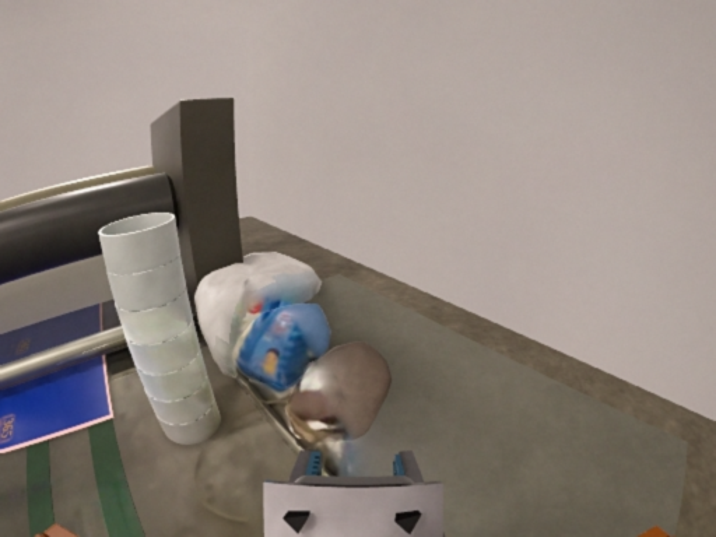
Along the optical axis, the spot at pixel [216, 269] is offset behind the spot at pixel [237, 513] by 378mm.
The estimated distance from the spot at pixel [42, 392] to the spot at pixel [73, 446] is 202mm.
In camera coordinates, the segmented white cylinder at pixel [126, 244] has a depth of 307mm.
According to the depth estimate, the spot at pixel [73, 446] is 350mm from the camera.
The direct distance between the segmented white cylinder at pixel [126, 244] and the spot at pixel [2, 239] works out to 470mm.
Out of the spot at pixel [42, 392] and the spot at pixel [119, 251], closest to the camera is the spot at pixel [119, 251].
